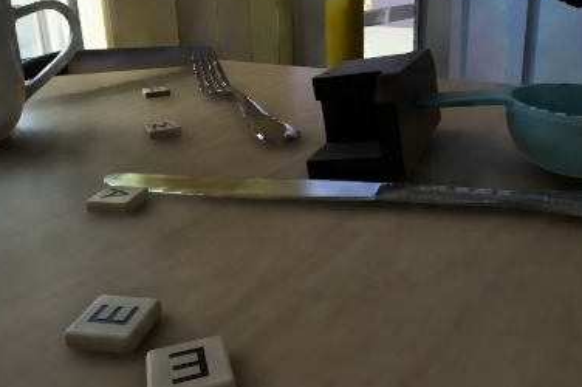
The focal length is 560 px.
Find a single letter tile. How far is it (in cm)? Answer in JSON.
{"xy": [109, 195], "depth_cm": 23.2}
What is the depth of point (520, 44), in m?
1.499
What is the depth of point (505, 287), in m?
0.168
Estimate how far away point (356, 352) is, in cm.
14.1
